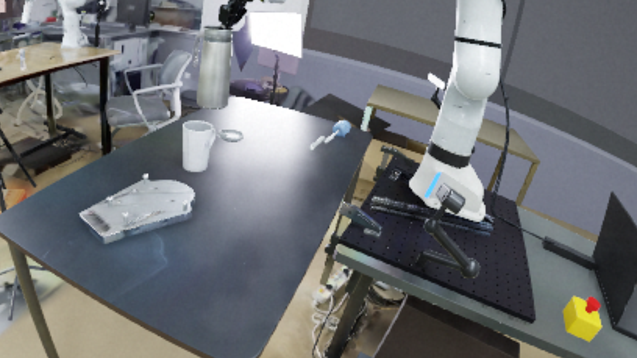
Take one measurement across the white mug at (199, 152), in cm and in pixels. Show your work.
True size ≈ 14.7 cm
Edge pixels: (199, 120), (199, 171)
Size in the image = 171 − 120 = 51 px
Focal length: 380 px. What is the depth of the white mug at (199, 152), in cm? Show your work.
Depth = focal length × true size / size in the image = 380 × 14.7 / 51 = 109.5 cm
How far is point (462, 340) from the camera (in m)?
1.085
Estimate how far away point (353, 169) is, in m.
1.222
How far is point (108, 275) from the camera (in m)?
0.665
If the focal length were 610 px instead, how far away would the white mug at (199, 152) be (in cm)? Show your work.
Depth = focal length × true size / size in the image = 610 × 14.7 / 51 = 175.8 cm
